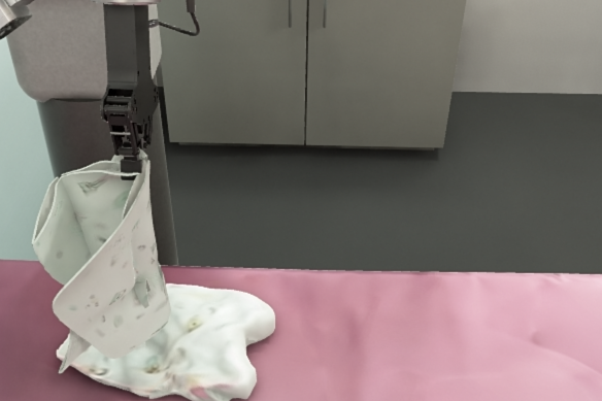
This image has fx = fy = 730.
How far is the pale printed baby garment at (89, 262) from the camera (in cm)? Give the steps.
Real size ≈ 10.1 cm
Edges: (46, 272), (156, 249)
Apparent size = √((156 − 46)² + (272 − 249)²) = 112 px
Distance from the camera = focal length × real size / apparent size = 730 × 10.1 / 112 = 65.8 cm
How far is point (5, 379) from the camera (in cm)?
77.3
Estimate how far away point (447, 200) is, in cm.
222.4
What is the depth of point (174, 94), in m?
2.313
